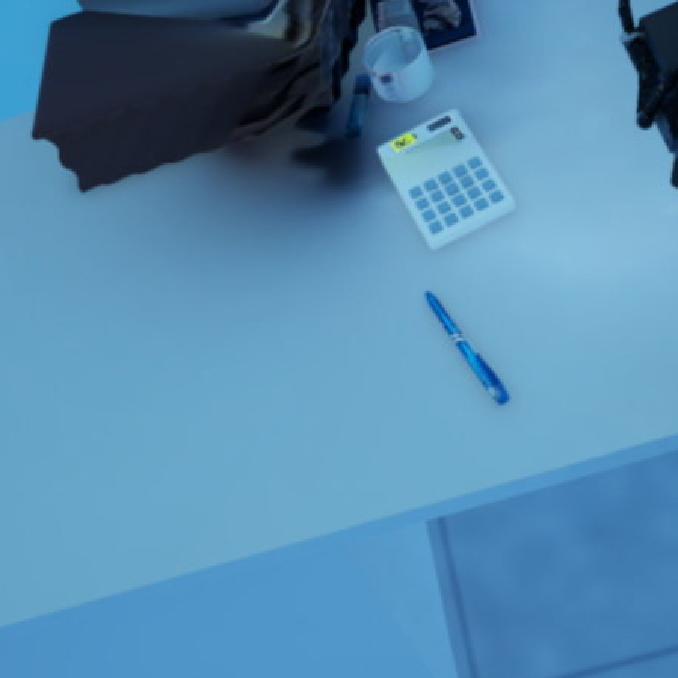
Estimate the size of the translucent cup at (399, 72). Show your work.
Actual size ≈ 8.1 cm
Endpoints: (385, 29), (409, 100)
Size in pixels = √((409 - 385)² + (100 - 29)²) = 75 px
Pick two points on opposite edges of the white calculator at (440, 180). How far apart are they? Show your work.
Actual size ≈ 9.2 cm
Endpoints: (403, 202), (485, 155)
Size in pixels = √((485 - 403)² + (202 - 155)²) = 95 px
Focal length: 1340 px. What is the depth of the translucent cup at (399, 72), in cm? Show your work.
Distance from the camera = focal length · actual size / size in pixels = 1340 · 8.1 / 75 = 144.7 cm
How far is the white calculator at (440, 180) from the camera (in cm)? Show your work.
Distance from the camera = focal length · actual size / size in pixels = 1340 · 9.2 / 95 = 129.8 cm
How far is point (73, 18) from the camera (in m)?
1.463
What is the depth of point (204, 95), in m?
1.382
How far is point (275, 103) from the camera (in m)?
1.401
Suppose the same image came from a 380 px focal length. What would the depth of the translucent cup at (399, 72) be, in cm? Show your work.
Distance from the camera = focal length · actual size / size in pixels = 380 · 8.1 / 75 = 41.0 cm
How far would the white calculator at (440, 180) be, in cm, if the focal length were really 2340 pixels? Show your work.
Distance from the camera = focal length · actual size / size in pixels = 2340 · 9.2 / 95 = 226.6 cm
